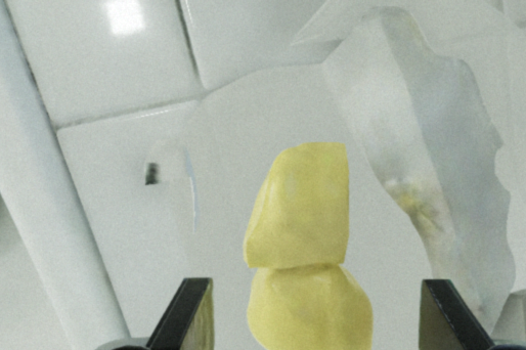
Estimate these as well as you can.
Prompt: Which direction along each gripper axis, and how far, to get the fingertips on point (25, 74)?
Response: Left 101 mm, then up 60 mm, then forward 57 mm

Prompt: Along the direction of approach, how far does point (309, 242) lie ahead of the tips?
Response: About 36 mm

Prompt: What is the depth gap between the gripper fingertips and point (62, 260), along the approach direction only?
Response: About 60 mm

